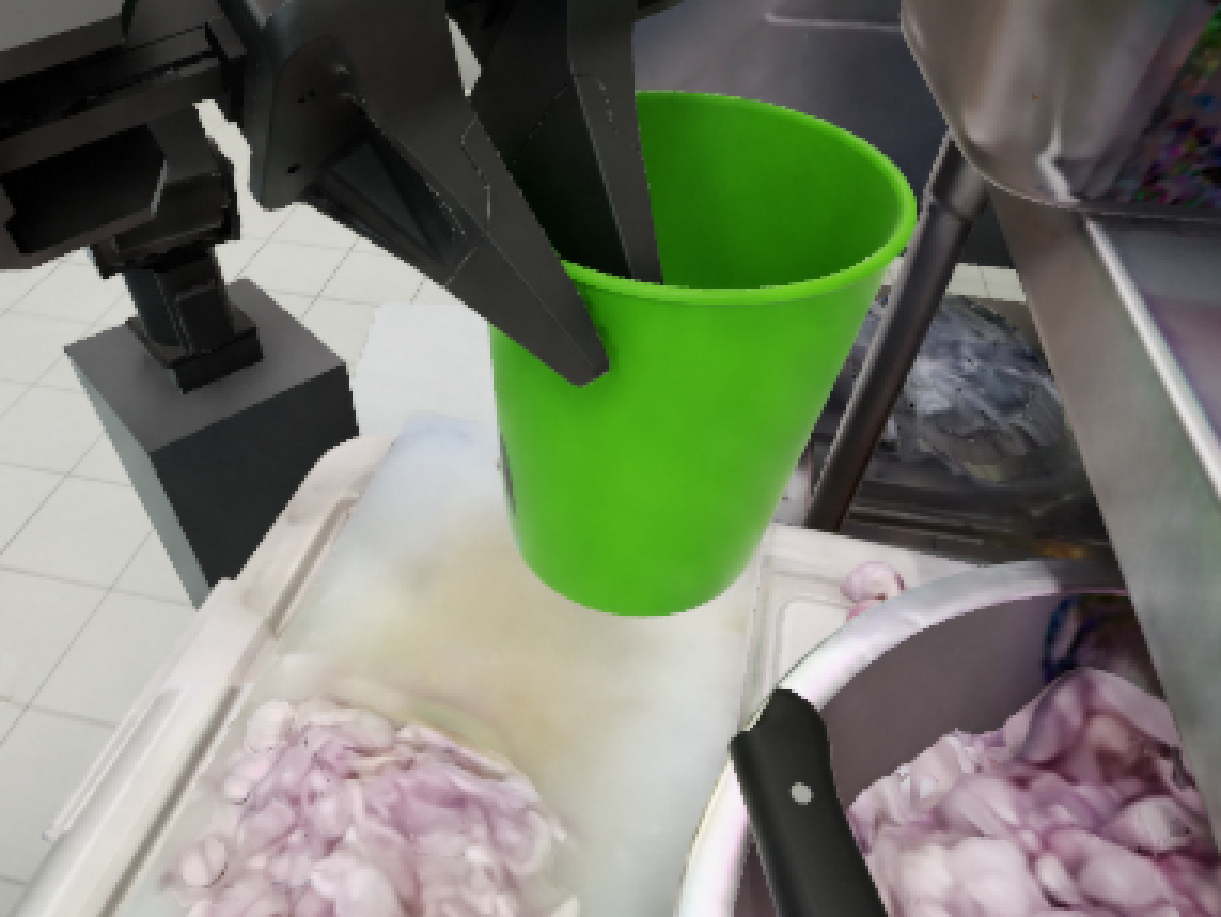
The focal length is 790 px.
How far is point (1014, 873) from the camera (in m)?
0.234
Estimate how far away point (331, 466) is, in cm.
46.7
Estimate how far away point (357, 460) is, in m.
0.471
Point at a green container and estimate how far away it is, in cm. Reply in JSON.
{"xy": [703, 370], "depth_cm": 16.0}
